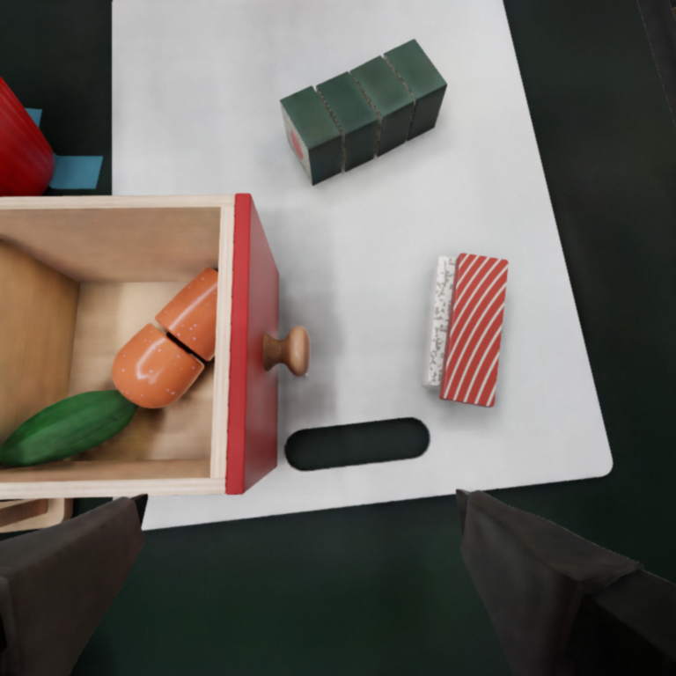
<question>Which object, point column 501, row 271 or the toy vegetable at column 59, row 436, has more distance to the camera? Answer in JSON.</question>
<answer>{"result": "point column 501, row 271"}</answer>
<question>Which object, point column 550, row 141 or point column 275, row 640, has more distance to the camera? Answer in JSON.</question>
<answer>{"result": "point column 550, row 141"}</answer>
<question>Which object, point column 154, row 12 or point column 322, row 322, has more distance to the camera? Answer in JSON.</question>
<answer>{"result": "point column 154, row 12"}</answer>
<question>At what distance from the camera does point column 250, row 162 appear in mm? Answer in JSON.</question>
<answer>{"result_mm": 265}</answer>
